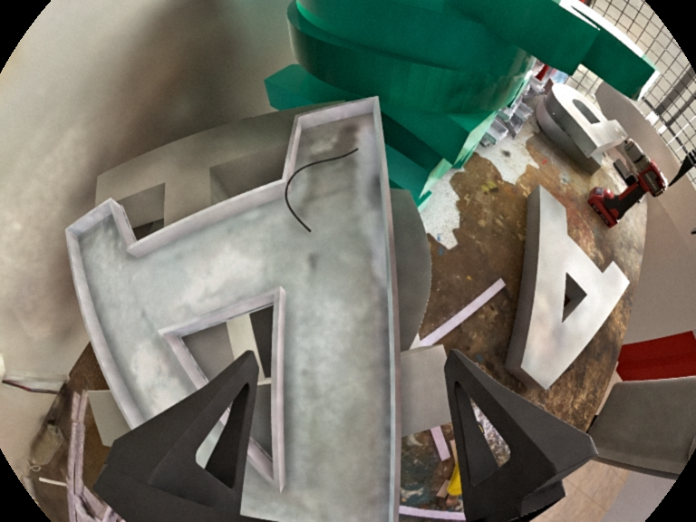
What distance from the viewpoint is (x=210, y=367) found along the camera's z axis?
0.481 feet

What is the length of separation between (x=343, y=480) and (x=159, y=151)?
0.307 metres

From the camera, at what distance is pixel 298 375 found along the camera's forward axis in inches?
5.70

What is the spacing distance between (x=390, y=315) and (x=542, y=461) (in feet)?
0.371

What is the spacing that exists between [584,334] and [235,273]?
54.6cm

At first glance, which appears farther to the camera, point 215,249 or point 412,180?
point 412,180

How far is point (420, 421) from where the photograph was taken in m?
0.138

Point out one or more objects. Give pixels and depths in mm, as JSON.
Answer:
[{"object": "silver metal letter", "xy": [557, 329], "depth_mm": 354}, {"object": "white strip", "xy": [496, 287], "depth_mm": 427}, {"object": "green letter", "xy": [454, 86], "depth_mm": 195}, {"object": "green lobed slab", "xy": [539, 32], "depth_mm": 104}, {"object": "red power drill", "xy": [601, 203], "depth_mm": 462}]

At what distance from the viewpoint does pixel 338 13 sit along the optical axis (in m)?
0.170

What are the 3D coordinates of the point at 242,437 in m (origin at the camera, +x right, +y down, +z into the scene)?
(-0.044, 0.073, 0.091)

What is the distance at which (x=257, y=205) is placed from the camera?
0.180 metres

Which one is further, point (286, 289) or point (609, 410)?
point (609, 410)

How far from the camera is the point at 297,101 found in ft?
1.038

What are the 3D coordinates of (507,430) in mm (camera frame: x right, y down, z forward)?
(49, 52, 62)

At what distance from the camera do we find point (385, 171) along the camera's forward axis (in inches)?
6.80

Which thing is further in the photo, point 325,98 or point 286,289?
point 325,98

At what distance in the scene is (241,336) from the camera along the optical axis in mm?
174

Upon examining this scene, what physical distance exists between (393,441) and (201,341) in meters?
0.130
